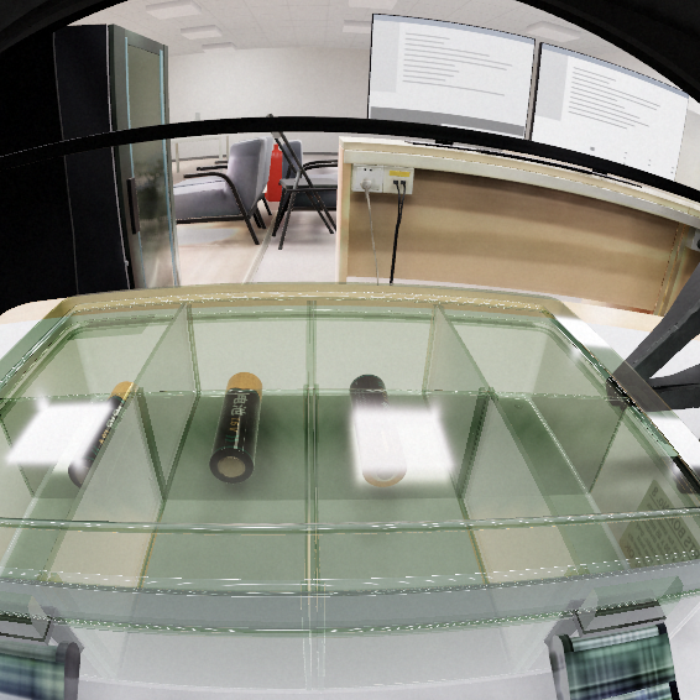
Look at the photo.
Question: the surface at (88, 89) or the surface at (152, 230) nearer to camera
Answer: surface at (88, 89)

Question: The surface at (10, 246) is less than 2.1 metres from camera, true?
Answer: Yes.

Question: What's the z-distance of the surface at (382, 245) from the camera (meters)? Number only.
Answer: 1.49

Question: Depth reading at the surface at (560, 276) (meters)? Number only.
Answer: 1.55

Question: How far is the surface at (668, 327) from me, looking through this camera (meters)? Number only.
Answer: 0.15

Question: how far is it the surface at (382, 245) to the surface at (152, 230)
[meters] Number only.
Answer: 0.76

